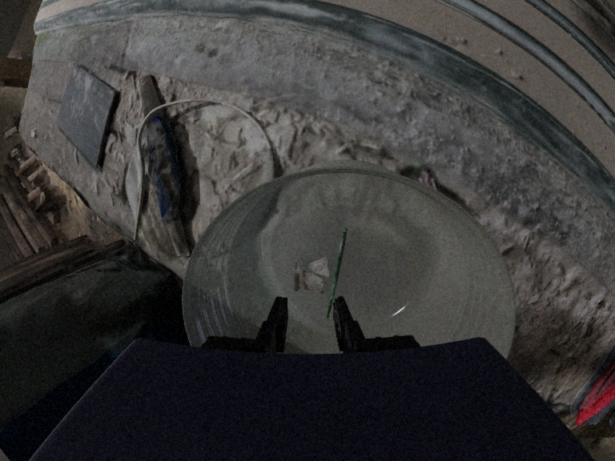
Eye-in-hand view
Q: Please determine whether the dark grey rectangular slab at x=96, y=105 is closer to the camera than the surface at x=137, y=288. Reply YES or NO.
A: YES
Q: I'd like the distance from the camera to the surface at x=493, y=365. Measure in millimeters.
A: 67 millimeters
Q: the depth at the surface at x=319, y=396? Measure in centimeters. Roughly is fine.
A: 6 centimeters
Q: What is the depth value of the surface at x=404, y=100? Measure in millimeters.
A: 194 millimeters
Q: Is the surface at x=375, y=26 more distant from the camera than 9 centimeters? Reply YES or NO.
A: YES
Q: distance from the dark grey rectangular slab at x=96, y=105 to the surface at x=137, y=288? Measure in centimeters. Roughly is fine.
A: 97 centimeters
